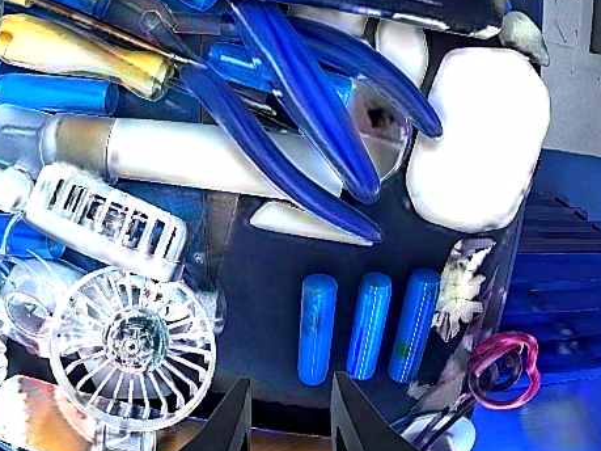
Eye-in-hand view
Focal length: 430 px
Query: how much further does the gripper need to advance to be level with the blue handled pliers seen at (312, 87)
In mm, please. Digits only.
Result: 50
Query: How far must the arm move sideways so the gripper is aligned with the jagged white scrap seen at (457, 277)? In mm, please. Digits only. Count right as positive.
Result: +73
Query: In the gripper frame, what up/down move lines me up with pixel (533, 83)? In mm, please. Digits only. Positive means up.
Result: +81
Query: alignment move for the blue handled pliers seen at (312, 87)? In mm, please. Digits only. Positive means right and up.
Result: [+7, +75]
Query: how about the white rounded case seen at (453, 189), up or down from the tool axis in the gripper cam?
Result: up
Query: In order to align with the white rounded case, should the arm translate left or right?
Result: right
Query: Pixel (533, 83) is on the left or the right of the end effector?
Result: right
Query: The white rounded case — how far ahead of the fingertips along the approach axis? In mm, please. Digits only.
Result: 64
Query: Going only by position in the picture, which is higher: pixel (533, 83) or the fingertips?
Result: pixel (533, 83)
